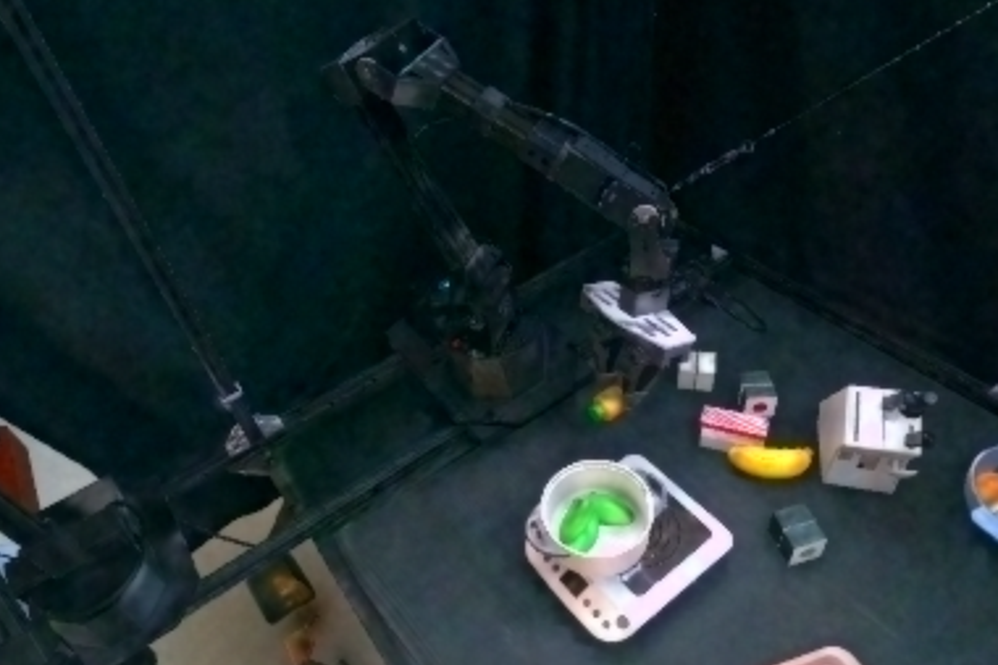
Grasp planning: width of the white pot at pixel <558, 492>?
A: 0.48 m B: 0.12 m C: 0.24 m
B
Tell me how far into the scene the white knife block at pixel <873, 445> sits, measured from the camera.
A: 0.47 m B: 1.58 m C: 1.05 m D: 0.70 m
D
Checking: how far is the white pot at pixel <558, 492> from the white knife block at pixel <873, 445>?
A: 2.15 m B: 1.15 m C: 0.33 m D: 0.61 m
C
